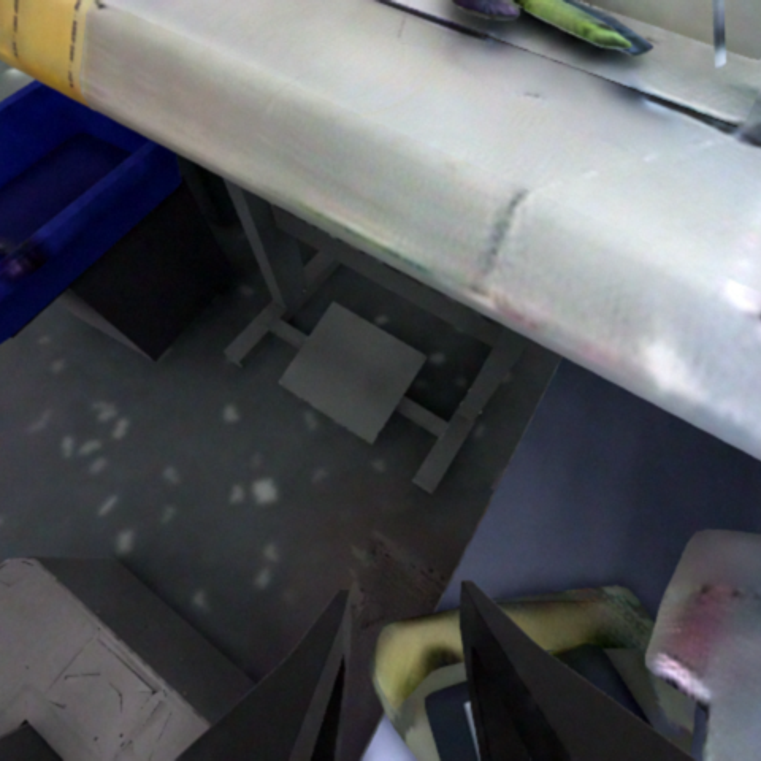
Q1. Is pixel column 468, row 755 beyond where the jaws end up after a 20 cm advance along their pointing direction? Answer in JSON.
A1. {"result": false}

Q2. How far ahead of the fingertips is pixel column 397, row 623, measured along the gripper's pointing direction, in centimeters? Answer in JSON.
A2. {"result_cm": 16.6}

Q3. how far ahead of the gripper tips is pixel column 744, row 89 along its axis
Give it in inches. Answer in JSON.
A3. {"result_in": 5.0}

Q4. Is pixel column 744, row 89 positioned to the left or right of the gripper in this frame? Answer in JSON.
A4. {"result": "right"}

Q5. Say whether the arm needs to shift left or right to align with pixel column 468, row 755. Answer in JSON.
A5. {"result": "right"}

